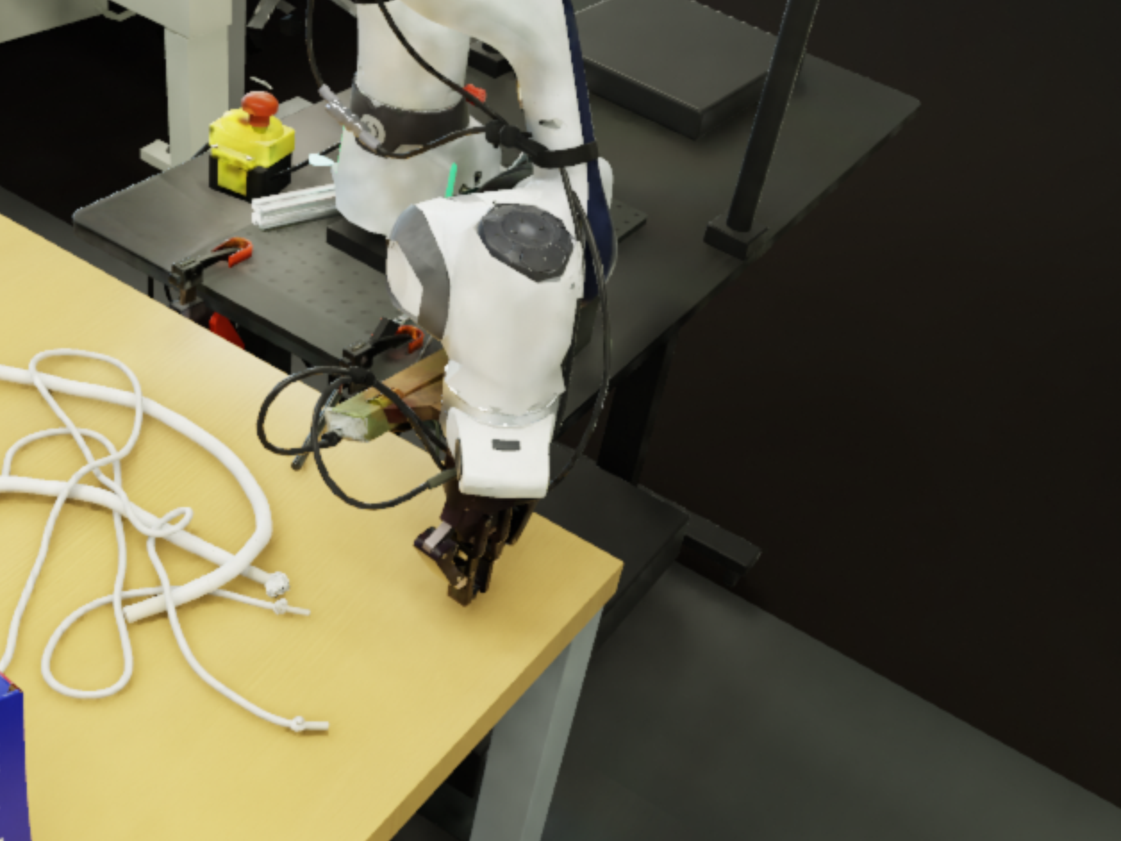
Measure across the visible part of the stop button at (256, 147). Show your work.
Actual size ≈ 9.2 cm
Opposite edges: (212, 147), (294, 147)
Apparent size = 294 - 212 = 82 px
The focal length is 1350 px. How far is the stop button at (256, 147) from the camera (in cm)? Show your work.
Depth = focal length × actual size / apparent size = 1350 × 9.2 / 82 = 151.5 cm
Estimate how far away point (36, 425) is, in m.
1.233
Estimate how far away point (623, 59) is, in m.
1.956
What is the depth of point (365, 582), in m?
1.164
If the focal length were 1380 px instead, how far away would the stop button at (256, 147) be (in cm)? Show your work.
Depth = focal length × actual size / apparent size = 1380 × 9.2 / 82 = 154.8 cm
